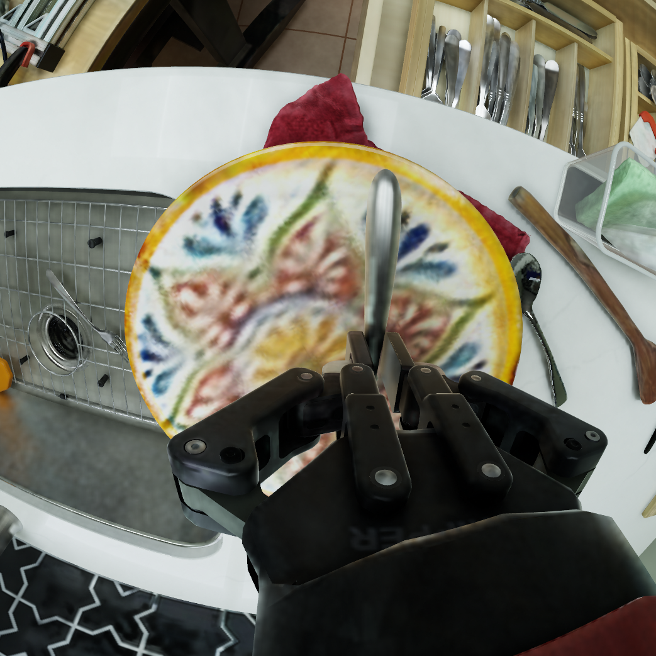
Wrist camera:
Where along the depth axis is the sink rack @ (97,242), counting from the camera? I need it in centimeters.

Maybe 43.9 centimeters.

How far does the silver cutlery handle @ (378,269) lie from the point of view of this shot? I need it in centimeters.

Roughly 15.1 centimeters from the viewpoint.

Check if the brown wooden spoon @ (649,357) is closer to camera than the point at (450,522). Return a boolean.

false

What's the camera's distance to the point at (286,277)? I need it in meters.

0.220 meters, roughly.

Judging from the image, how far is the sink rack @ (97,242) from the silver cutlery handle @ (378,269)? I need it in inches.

Around 18.3 inches.

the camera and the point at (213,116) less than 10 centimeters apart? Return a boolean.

false

